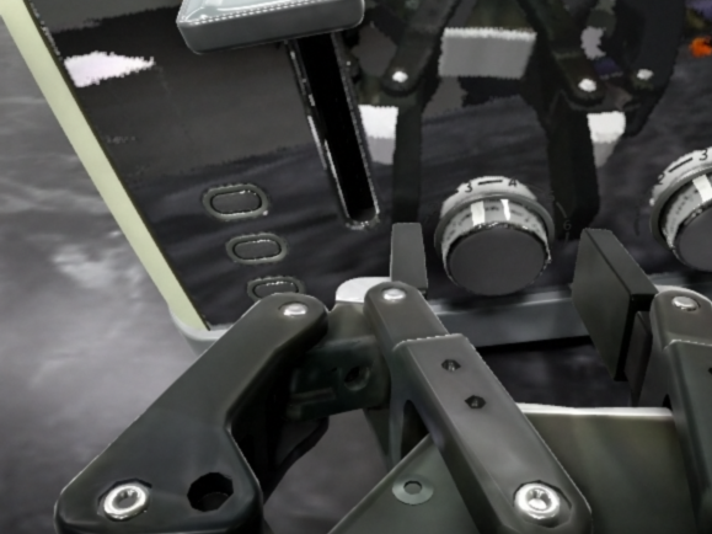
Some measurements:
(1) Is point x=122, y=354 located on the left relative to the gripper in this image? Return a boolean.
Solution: True
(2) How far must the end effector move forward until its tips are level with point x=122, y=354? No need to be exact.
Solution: 5 centimeters
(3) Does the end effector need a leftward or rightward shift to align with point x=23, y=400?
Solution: Left
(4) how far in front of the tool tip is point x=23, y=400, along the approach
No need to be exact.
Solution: 4 centimeters
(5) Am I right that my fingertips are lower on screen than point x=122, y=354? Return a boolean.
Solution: False
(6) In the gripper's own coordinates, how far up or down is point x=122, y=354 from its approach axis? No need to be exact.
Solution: Down by 6 centimeters
